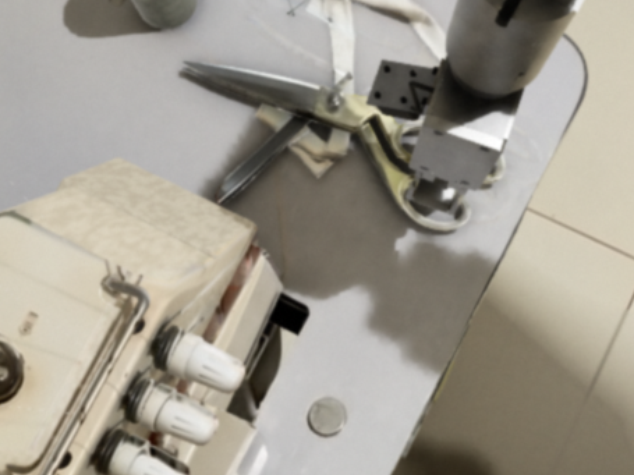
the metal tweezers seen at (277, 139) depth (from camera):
0.74 m
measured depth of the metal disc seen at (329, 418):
0.70 m
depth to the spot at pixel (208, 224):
0.60 m
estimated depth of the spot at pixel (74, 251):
0.53 m
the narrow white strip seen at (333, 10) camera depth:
0.77 m
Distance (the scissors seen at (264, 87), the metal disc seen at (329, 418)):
0.23 m
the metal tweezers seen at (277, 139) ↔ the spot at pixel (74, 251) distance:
0.25 m
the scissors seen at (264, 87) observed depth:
0.74 m
